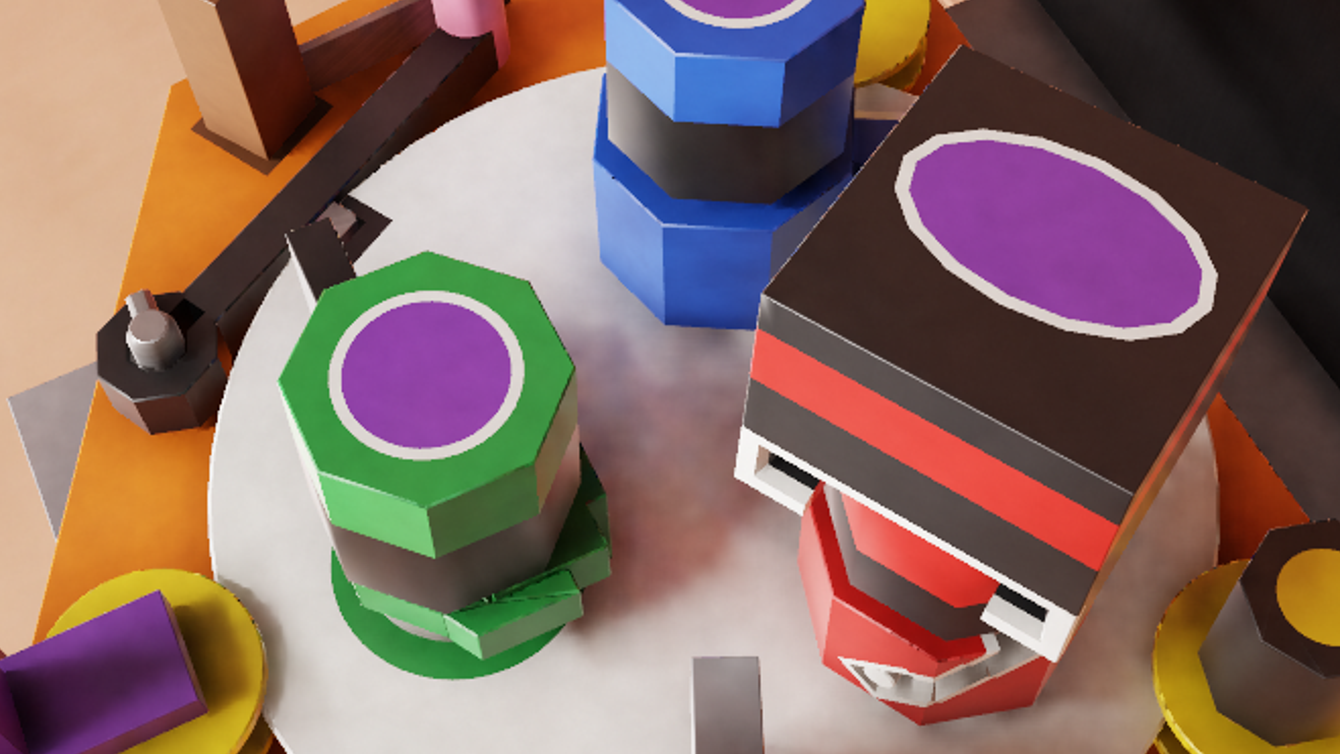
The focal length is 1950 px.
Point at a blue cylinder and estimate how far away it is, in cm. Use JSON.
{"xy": [773, 25], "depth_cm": 25.3}
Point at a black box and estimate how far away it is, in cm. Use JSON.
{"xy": [960, 342], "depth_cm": 19.7}
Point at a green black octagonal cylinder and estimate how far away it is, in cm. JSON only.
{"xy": [478, 500], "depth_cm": 23.4}
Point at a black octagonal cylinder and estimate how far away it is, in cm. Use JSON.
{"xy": [1292, 643], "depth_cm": 24.1}
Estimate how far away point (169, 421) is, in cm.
30.6
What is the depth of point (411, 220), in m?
0.32
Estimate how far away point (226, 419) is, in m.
0.30
